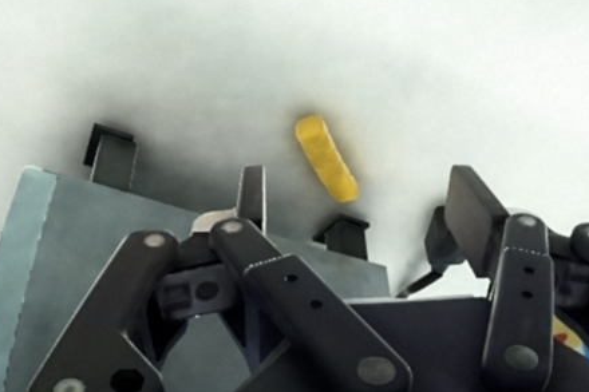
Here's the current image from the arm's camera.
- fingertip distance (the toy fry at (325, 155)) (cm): 4.8
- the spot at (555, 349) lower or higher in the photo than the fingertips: lower
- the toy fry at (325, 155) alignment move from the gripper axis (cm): left: 0.5, down: 1.0
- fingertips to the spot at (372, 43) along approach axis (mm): 35
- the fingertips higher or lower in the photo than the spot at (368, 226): higher
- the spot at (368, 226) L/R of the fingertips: right
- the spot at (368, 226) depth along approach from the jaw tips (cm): 7.8
